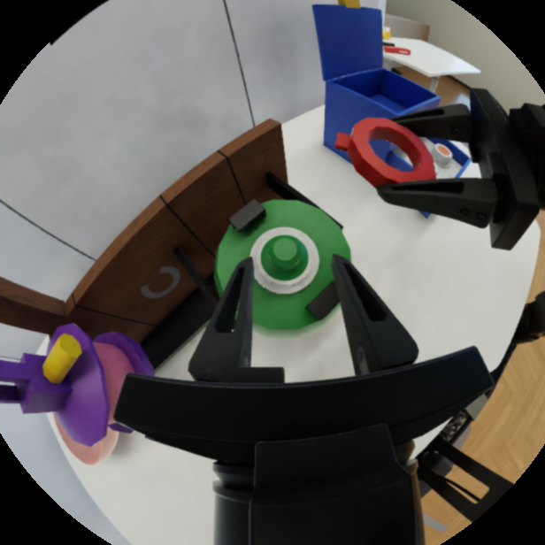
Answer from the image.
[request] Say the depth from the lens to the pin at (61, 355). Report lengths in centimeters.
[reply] 8.1 centimeters.
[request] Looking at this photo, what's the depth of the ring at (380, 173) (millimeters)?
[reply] 109 millimeters.
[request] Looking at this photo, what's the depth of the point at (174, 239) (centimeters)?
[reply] 19.2 centimeters.
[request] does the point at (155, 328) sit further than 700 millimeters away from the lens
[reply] Nope.
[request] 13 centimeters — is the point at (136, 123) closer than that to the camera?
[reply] Nope.
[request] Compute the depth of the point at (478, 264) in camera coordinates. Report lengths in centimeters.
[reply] 24.5 centimeters.
